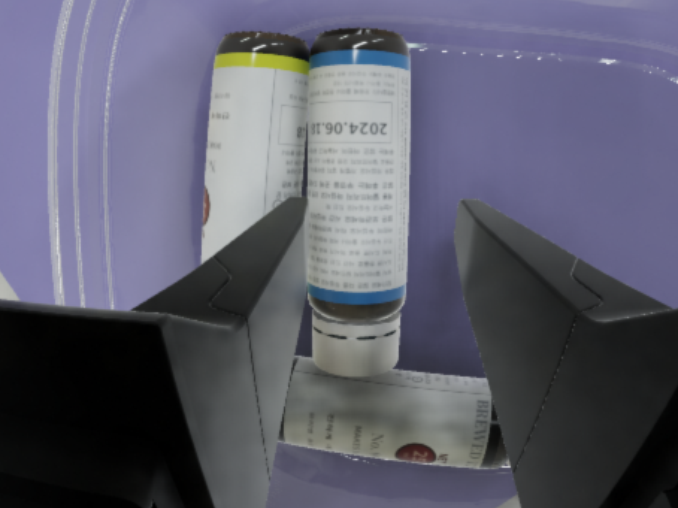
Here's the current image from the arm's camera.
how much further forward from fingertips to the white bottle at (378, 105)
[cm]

0.9cm

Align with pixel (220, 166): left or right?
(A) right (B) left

B

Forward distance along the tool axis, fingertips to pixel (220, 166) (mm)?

9mm

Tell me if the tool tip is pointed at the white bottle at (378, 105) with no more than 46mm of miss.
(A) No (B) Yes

B

